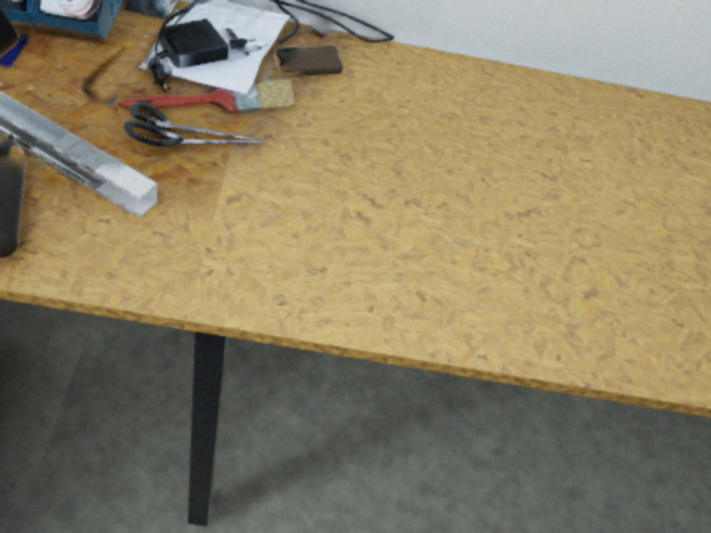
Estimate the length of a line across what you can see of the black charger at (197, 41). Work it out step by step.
Real size ≈ 8.6 cm
Edge pixels: (165, 48), (222, 37)
Size in pixels = sqrt((222 - 165)^2 + (48 - 37)^2) = 58 px
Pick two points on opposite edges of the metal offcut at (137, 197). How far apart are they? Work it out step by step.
Real size ≈ 5.1 cm
Edge pixels: (125, 210), (153, 182)
Size in pixels = sqrt((153 - 125)^2 + (210 - 182)^2) = 40 px
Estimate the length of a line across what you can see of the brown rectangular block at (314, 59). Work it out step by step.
Real size ≈ 10.4 cm
Edge pixels: (275, 62), (340, 58)
Size in pixels = sqrt((340 - 275)^2 + (62 - 58)^2) = 65 px
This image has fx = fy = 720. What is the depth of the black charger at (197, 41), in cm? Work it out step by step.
Distance = focal length * real size / size in pixels = 720 * 8.6 / 58 = 106.8 cm
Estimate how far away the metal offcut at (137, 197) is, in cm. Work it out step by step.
Distance = focal length * real size / size in pixels = 720 * 5.1 / 40 = 91.8 cm
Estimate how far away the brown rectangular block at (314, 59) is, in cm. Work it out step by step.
Distance = focal length * real size / size in pixels = 720 * 10.4 / 65 = 115.2 cm
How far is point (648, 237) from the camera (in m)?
1.009
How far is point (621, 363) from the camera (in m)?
0.864
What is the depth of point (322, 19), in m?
1.213
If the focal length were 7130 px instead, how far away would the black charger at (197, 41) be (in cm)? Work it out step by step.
Distance = focal length * real size / size in pixels = 7130 * 8.6 / 58 = 1057.2 cm
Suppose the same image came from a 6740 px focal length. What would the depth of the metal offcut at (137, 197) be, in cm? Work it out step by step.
Distance = focal length * real size / size in pixels = 6740 * 5.1 / 40 = 859.4 cm
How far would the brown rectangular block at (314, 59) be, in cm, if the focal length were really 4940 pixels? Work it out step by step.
Distance = focal length * real size / size in pixels = 4940 * 10.4 / 65 = 790.4 cm
